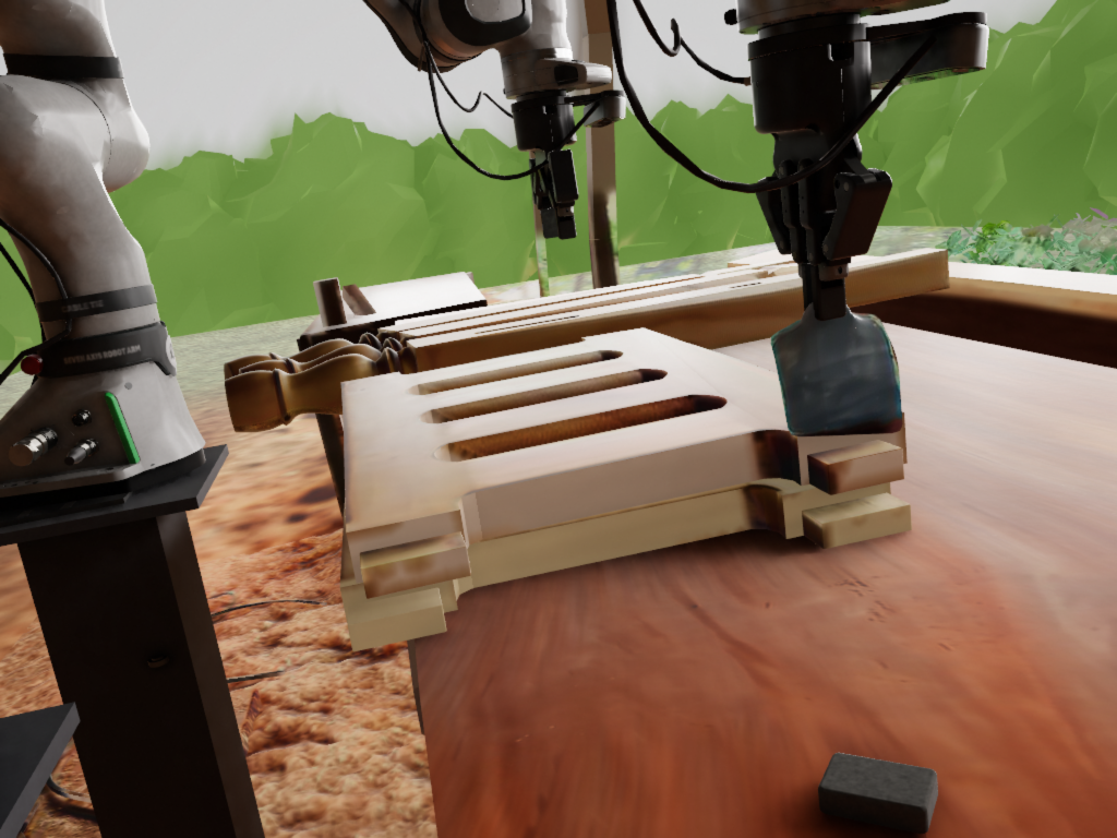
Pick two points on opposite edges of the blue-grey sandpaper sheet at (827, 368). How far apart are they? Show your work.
Real span ≈ 8.8 cm
Endpoints: (777, 372), (897, 364)
Span in the image = √((897 - 777)² + (372 - 364)²) = 120 px
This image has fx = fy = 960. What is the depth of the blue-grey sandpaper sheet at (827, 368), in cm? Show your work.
Distance = focal length · real span / span in the image = 960 · 8.8 / 120 = 70.4 cm
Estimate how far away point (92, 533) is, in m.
0.962
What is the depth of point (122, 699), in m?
1.002
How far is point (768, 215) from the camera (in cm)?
68.0
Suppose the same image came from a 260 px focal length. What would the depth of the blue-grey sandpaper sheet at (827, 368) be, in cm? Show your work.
Distance = focal length · real span / span in the image = 260 · 8.8 / 120 = 19.1 cm
